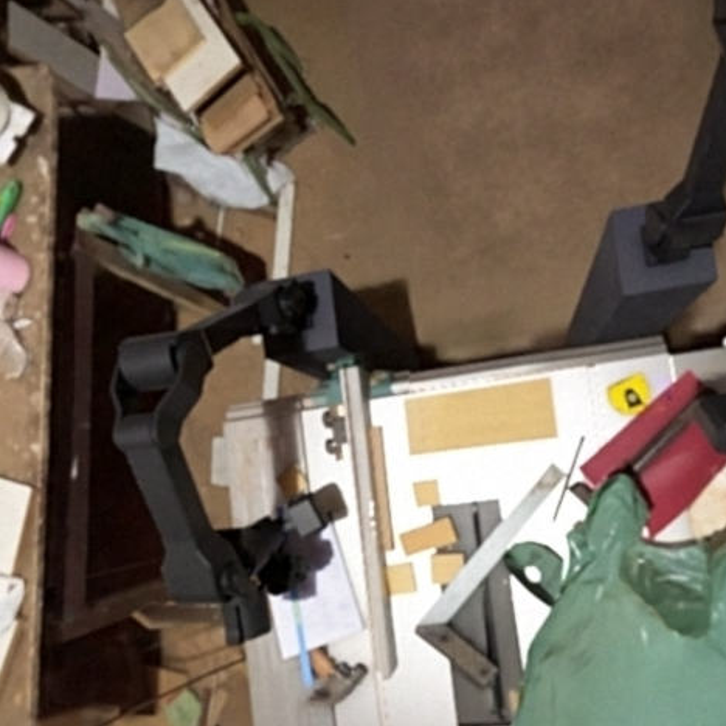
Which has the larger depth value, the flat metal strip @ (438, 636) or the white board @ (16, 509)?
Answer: The white board.
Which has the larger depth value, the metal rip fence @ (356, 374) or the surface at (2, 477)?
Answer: The surface at (2, 477).
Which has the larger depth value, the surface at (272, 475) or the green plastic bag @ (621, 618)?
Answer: The surface at (272, 475).
